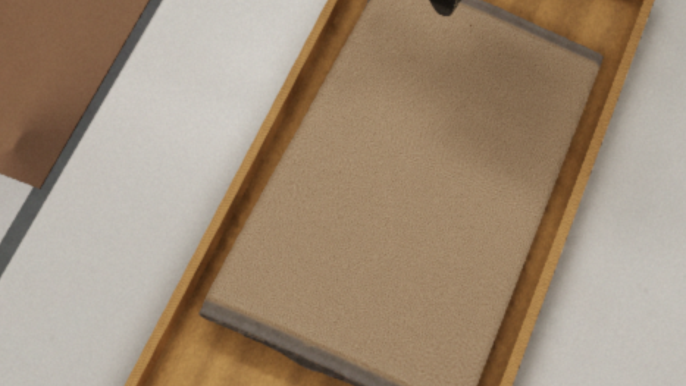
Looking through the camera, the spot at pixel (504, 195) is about 85 centimetres away.
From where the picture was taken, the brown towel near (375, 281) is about 82 centimetres away.
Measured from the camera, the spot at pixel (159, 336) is 82 centimetres away.
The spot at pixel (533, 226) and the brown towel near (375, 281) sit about 13 centimetres from each other.
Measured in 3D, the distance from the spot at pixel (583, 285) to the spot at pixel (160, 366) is 33 centimetres.
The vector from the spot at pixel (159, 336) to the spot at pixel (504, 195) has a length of 28 centimetres.
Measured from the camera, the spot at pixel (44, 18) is 189 centimetres away.
